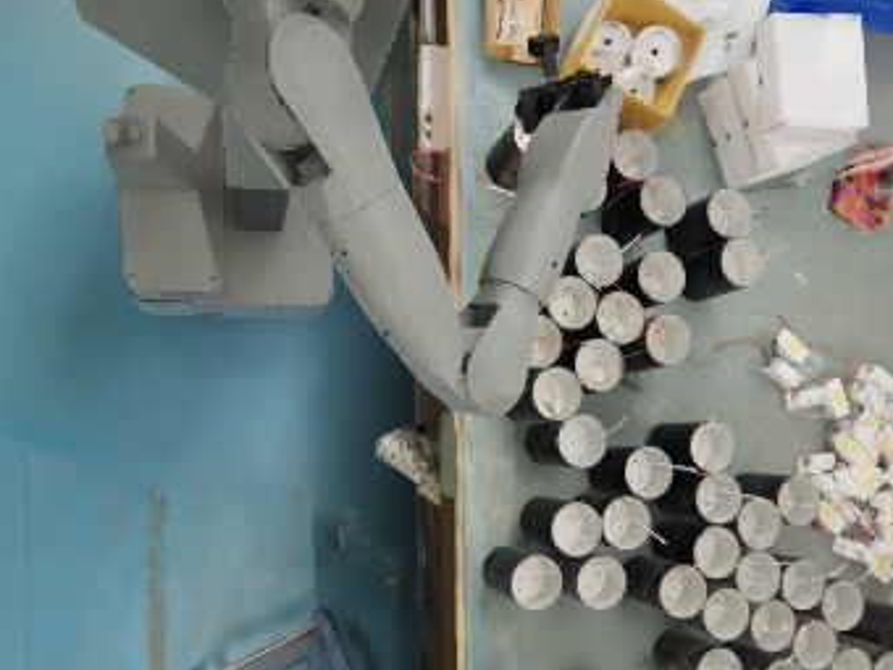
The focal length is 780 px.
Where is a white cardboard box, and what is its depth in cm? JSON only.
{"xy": [797, 59], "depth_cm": 143.7}
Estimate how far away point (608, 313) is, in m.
1.475
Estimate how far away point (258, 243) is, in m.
1.966
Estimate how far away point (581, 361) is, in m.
1.460
